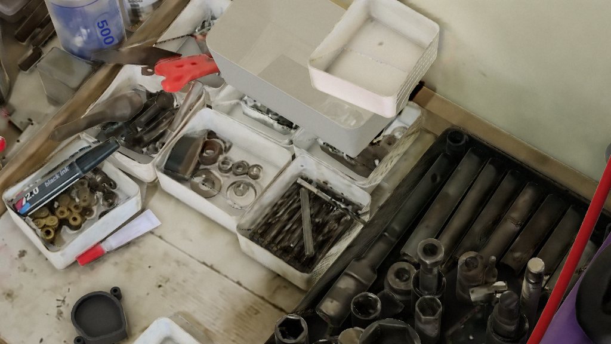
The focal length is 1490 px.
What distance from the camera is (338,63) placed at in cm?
144.6

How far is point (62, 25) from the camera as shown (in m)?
1.520

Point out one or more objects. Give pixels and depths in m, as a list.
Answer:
- small grey box [59,84]: 1.554 m
- grey plastic box [341,140]: 1.453 m
- stepped metal cylinder [508,310]: 1.289 m
- long upright socket [432,258]: 1.321 m
- white bin [386,71]: 1.437 m

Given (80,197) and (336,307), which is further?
(80,197)

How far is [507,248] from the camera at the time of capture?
146.1 cm

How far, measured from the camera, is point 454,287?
4.727 feet

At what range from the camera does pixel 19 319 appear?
1.448 metres

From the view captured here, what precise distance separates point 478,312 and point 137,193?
0.355 m

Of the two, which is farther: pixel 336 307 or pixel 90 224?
pixel 90 224

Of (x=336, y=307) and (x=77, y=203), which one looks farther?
(x=77, y=203)

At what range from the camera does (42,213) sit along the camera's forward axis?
149.7 centimetres

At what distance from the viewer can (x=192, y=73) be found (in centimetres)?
152.4

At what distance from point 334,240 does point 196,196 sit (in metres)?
0.145

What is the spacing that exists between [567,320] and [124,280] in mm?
455

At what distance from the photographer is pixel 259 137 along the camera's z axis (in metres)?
1.503

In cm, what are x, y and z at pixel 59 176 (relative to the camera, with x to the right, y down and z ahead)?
(-24.4, 0.4, 148.0)

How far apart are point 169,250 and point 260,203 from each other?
103 millimetres

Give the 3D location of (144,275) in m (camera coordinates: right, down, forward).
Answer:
(-0.158, 0.102, 1.467)
